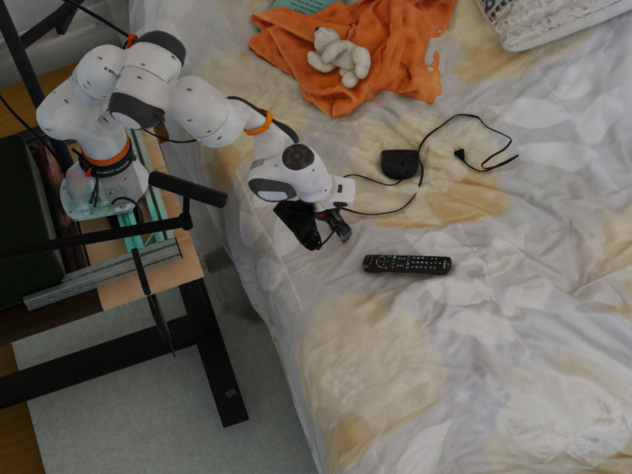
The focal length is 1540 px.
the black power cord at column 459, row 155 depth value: 3.79 m
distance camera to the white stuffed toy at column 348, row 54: 3.92 m
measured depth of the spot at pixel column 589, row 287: 3.48 m
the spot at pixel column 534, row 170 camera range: 3.75 m
